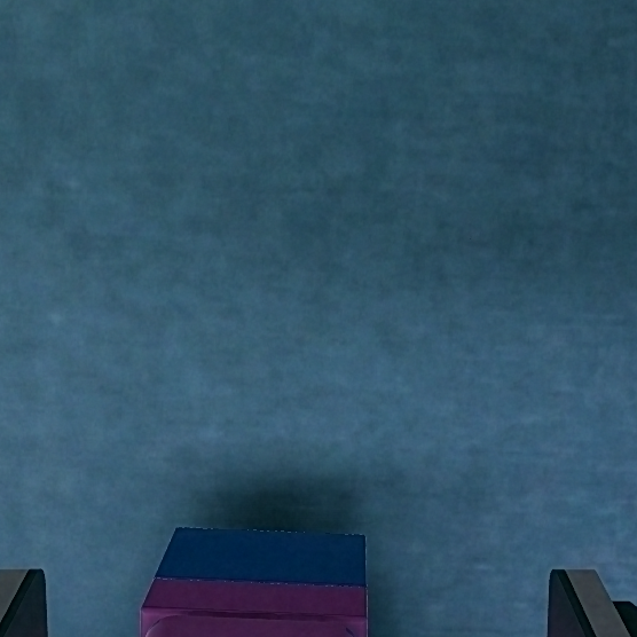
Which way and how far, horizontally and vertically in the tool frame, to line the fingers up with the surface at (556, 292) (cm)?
8.5 right / 1.2 up

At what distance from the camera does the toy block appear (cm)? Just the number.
31.9

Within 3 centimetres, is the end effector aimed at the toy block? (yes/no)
no

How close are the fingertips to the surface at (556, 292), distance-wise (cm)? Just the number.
18.8

